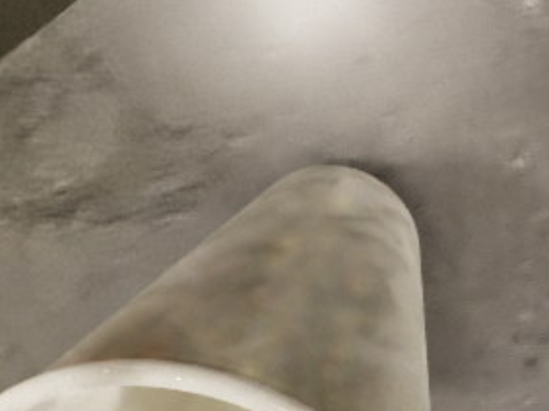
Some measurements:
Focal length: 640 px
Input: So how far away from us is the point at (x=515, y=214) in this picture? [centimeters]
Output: About 23.0cm.
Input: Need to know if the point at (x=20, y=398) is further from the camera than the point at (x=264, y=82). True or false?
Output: False.
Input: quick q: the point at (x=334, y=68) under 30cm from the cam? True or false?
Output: True.
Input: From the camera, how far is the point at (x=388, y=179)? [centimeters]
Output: About 24.0cm.
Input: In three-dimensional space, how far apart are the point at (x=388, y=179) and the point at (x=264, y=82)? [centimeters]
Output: About 5.9cm.
